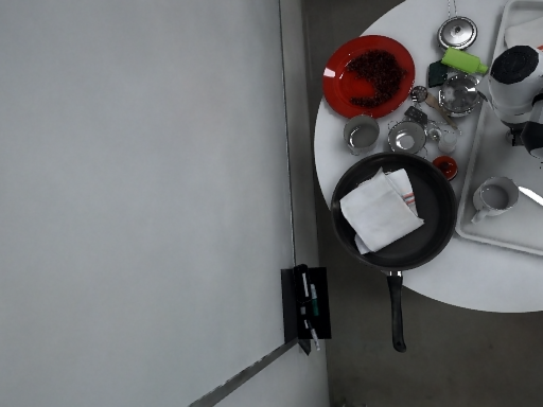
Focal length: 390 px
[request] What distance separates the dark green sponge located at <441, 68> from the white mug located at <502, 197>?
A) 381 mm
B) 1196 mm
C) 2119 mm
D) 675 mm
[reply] A
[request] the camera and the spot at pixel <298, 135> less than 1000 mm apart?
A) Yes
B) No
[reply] B
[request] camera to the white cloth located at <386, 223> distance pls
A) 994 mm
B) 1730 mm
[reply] A
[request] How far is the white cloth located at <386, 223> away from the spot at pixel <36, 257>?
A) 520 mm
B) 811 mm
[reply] B
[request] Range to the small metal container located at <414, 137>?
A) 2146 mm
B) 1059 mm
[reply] B
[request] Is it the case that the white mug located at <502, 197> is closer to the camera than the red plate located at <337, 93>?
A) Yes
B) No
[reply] A
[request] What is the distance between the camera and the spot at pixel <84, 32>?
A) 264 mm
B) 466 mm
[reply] B
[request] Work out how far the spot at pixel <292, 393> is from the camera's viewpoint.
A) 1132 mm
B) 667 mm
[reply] A
